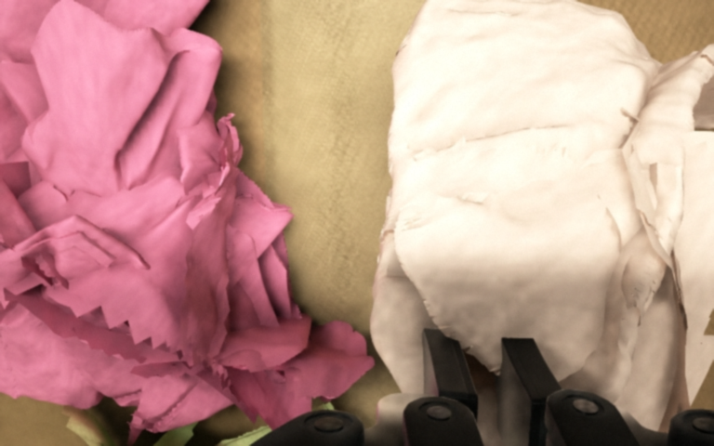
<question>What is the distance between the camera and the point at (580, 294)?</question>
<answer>158 mm</answer>
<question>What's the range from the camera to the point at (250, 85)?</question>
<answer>294 mm</answer>
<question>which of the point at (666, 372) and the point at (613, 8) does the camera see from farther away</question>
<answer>the point at (613, 8)</answer>
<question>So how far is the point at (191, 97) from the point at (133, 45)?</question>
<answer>30 mm</answer>
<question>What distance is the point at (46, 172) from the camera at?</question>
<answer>261 mm</answer>
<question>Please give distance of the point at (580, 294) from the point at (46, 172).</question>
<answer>192 mm</answer>
